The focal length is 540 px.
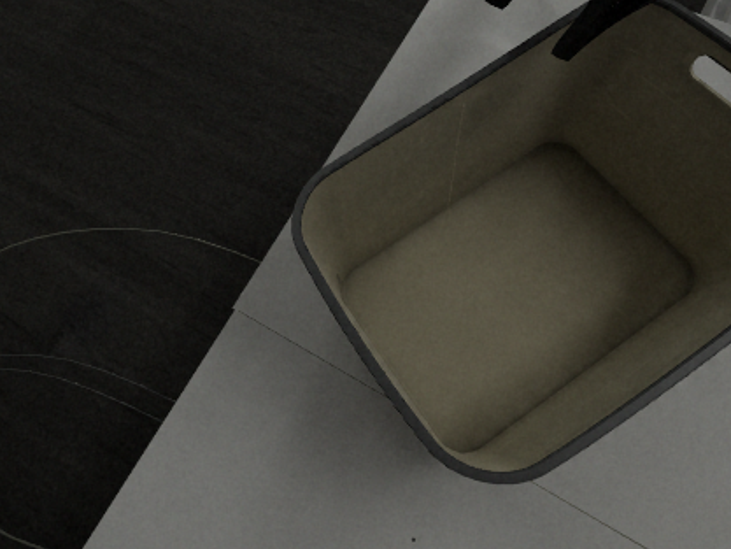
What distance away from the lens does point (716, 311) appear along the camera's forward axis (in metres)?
0.423

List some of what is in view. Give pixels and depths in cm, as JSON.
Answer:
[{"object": "beige bin", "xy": [558, 299], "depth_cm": 57.6}]

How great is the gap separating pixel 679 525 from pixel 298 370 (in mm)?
374

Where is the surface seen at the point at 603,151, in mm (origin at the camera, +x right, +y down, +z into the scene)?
(251, -132, 586)

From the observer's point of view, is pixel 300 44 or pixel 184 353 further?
pixel 300 44

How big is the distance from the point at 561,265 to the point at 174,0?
5.379ft

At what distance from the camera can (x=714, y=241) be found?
0.535m

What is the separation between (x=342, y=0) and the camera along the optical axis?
164.9 centimetres

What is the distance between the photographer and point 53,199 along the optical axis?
147.4cm

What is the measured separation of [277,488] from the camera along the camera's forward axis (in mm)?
533

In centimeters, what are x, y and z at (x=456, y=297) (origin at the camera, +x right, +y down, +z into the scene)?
(9.4, 2.3, 58.0)

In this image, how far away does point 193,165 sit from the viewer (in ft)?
4.889

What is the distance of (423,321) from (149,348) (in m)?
0.986

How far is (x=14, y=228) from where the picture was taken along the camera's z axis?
145.0 cm

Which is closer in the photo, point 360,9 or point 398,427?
point 398,427

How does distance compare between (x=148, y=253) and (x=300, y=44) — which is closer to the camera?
(x=148, y=253)

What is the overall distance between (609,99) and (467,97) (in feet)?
0.624

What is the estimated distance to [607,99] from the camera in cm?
54.0
